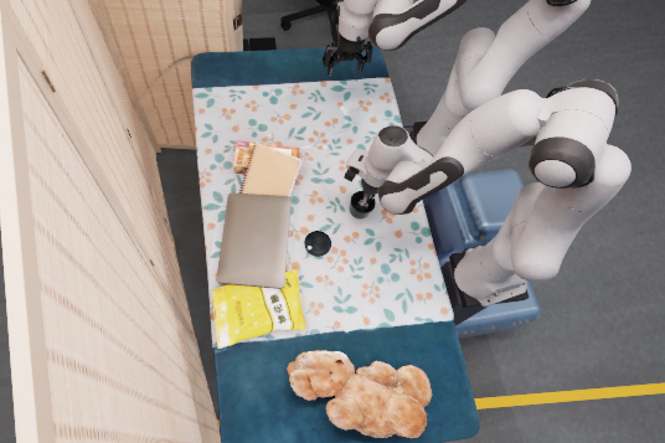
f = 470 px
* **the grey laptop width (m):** 0.20
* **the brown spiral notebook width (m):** 0.16
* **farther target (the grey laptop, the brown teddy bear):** grey laptop
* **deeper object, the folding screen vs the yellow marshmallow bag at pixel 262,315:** yellow marshmallow bag
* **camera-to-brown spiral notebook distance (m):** 1.48
